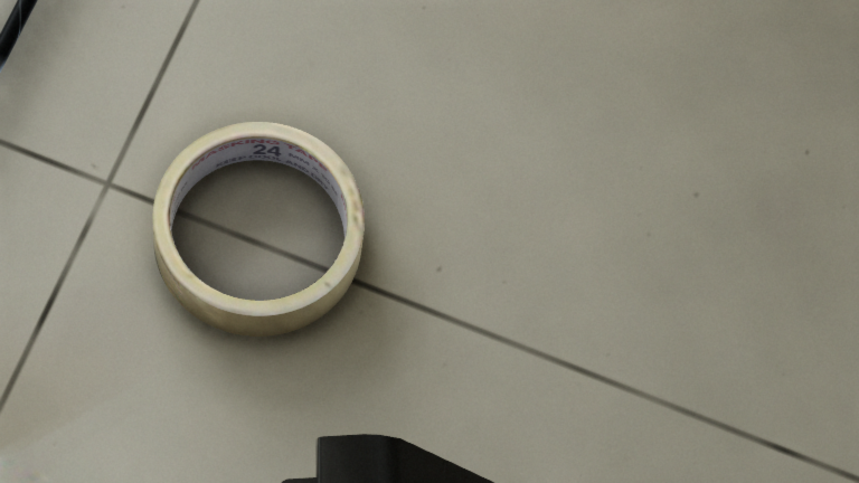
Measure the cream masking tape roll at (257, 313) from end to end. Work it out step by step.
Real size: about 9.5 cm
Endpoints: (258, 122), (258, 336)
Size in the image = 336 - 122 = 214 px
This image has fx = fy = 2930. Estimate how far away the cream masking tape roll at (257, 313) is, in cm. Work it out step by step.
Depth = focal length * real size / size in the image = 2930 * 9.5 / 214 = 130.1 cm
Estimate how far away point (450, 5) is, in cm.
134.5
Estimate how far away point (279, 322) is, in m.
1.262
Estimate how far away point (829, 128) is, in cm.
133.5
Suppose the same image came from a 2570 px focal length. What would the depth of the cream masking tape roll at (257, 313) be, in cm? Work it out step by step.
Depth = focal length * real size / size in the image = 2570 * 9.5 / 214 = 114.1 cm
